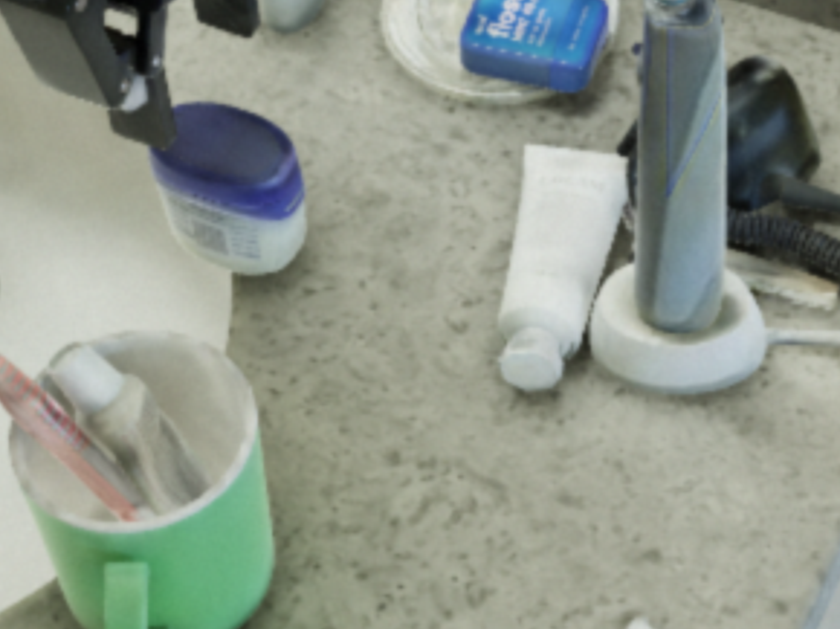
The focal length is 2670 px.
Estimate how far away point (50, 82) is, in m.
0.83
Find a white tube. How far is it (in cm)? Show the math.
Location: (563, 282)
Opposite edges: (512, 244), (605, 258)
Apparent size = sqrt((605 - 512)**2 + (258 - 244)**2) = 94 px
Real size ~ 3.4 cm
Distance = focal length * real size / apparent size = 2670 * 3.4 / 94 = 96.6 cm
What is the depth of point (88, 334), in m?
1.13
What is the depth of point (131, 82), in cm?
83.6
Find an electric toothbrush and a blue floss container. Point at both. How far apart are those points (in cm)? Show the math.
Electric toothbrush: at (676, 230), depth ~ 89.0 cm
Blue floss container: at (557, 53), depth ~ 101.4 cm
Offset in the image plane ~ 8.5 cm
Depth offset = 101.4 - 89.0 = 12.4 cm
Straight-line distance = sqrt(offset in the image plane**2 + depth offset**2) = sqrt(8.5**2 + 12.4**2) = 15.0 cm
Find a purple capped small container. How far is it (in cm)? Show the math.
Location: (227, 149)
Opposite edges: (222, 104), (231, 272)
Apparent size = sqrt((231 - 222)**2 + (272 - 104)**2) = 168 px
Real size ~ 6.2 cm
Distance = focal length * real size / apparent size = 2670 * 6.2 / 168 = 98.5 cm
